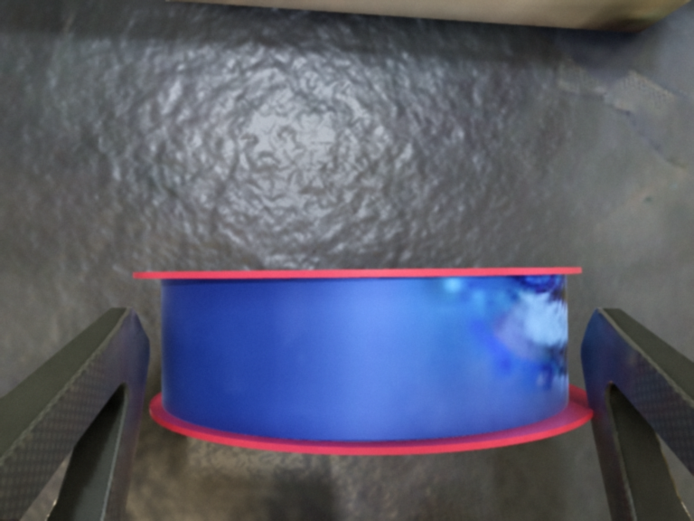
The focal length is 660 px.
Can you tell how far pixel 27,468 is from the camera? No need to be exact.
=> I'd say 0.09 meters.
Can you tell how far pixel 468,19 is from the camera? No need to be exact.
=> I'd say 0.20 meters.
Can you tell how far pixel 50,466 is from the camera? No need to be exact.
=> I'd say 0.09 meters.
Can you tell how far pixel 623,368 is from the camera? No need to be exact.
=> I'd say 0.11 meters.
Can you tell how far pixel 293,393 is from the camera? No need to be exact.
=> I'd say 0.11 meters.
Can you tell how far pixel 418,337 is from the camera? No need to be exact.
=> I'd say 0.11 meters.
